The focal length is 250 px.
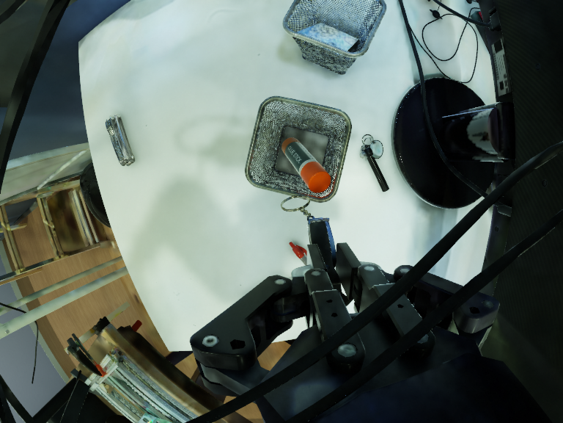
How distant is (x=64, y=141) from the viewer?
795 mm

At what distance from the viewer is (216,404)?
512 mm

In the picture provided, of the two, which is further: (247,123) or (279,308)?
(247,123)

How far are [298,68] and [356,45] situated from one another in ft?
0.32

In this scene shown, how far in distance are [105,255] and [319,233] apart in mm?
1637

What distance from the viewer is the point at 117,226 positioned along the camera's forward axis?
425mm

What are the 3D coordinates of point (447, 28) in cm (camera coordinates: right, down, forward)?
(28.2, -31.0, 28.7)

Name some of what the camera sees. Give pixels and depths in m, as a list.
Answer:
- black cable (402, 4): 0.282 m
- multitool (114, 133): 0.360 m
- mesh container (305, 136): 0.354 m

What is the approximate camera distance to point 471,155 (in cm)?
24.7

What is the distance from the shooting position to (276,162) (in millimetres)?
365

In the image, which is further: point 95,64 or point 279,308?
point 95,64

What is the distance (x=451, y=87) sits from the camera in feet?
0.97

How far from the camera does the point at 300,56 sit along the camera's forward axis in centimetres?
33.4

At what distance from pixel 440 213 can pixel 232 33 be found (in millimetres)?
440

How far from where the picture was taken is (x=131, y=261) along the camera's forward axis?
0.43 metres

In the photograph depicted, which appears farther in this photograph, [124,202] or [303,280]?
[124,202]

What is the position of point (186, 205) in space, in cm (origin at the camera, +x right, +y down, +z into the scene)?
(-15.5, -1.0, 39.8)

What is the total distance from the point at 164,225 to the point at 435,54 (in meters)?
0.54
